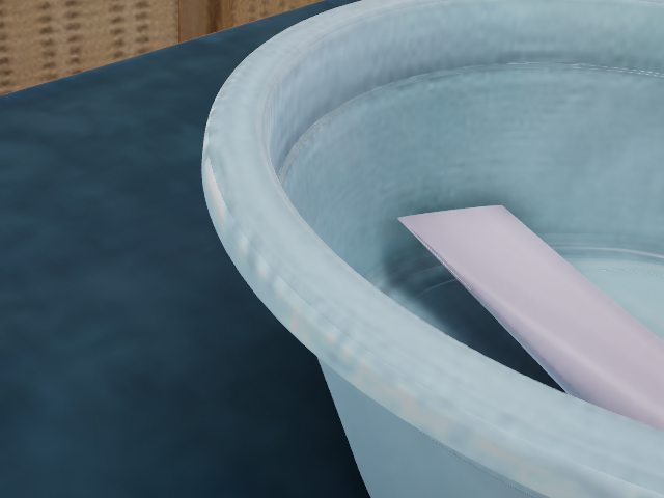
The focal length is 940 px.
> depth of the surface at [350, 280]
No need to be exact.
approx. 17cm
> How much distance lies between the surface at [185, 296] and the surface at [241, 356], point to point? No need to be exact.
approx. 4cm
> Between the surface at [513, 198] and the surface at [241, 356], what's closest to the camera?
the surface at [241, 356]
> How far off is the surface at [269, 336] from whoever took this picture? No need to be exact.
approx. 31cm
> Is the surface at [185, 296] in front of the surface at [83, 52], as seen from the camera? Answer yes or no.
yes
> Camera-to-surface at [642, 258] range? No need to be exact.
approx. 36cm
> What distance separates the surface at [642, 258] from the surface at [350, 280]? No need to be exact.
approx. 22cm
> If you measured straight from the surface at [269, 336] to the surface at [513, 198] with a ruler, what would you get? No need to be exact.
approx. 11cm
